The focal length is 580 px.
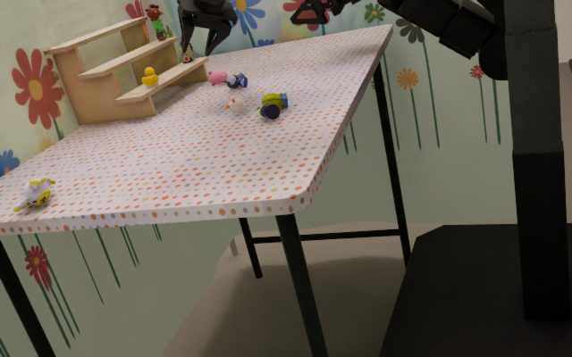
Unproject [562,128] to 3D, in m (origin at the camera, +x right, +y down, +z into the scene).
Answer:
(1.187, -0.213, 2.484)

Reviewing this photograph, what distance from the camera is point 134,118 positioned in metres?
1.191

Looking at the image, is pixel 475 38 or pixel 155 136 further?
pixel 475 38

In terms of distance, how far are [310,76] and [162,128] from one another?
324 mm

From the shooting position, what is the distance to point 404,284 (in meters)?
1.317

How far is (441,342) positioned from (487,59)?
1.895 feet

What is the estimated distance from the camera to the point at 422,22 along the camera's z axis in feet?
3.933

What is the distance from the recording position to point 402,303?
1256 mm

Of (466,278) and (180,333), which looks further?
(180,333)

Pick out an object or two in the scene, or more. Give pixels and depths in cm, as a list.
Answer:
- round toy figurine (231, 79): 121.9 cm
- wooden display shelf (82, 91): 120.5 cm
- purple yellow toy fruit (274, 111): 95.9 cm

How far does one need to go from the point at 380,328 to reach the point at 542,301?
55.1cm

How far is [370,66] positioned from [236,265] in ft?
3.578

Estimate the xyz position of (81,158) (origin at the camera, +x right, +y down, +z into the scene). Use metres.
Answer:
(-0.357, -0.035, 1.012)

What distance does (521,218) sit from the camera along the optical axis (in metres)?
1.035

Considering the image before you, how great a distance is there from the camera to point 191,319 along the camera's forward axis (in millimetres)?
1803

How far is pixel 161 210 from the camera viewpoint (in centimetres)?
72.5

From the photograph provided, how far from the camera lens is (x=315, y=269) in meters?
1.901

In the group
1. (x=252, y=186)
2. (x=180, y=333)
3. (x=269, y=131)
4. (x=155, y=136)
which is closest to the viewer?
(x=252, y=186)
